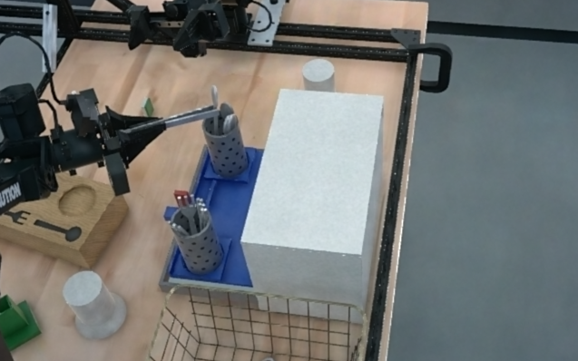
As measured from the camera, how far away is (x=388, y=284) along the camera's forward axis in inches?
43.35

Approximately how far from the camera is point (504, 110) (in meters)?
2.390

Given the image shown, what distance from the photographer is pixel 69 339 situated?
3.606 ft

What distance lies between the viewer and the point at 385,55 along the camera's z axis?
138.3 cm

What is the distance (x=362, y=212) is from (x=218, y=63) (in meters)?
0.621

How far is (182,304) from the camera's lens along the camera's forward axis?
3.664 ft

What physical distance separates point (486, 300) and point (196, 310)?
1.126 metres

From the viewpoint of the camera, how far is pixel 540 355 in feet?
6.136

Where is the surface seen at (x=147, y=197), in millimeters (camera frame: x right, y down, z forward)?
(-250, 30, 1250)

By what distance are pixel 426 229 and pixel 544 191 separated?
39.9cm

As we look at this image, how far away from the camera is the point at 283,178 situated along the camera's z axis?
0.987 meters

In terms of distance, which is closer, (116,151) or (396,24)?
(116,151)

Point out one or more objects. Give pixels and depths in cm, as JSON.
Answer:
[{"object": "wire basket", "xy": [362, 346], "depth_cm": 91.4}]

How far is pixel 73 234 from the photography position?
1.138 meters

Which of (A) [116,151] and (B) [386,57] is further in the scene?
(B) [386,57]

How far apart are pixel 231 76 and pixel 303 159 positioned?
465 millimetres

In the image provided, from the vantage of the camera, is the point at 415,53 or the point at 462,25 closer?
the point at 415,53

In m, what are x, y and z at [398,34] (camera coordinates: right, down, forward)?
(0.220, -0.292, 1.406)
